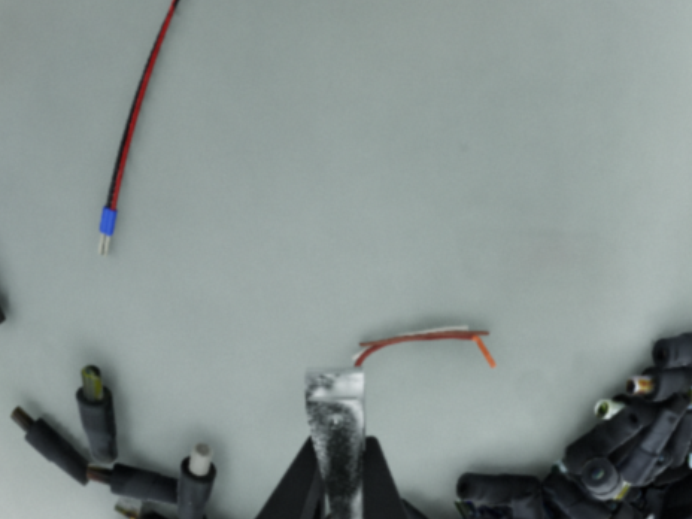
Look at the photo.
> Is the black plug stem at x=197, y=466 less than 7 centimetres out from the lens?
No
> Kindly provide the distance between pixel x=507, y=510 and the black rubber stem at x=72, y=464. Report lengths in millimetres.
Roughly 232 millimetres in a straight line.
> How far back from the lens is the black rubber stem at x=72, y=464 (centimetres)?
I'd say 15.6 centimetres.
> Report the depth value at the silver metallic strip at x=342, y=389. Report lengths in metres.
The silver metallic strip at x=342, y=389 sits about 0.074 metres away.
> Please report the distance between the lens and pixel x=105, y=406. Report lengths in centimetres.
I'd estimate 14.0 centimetres.
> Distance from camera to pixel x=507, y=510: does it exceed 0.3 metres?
No
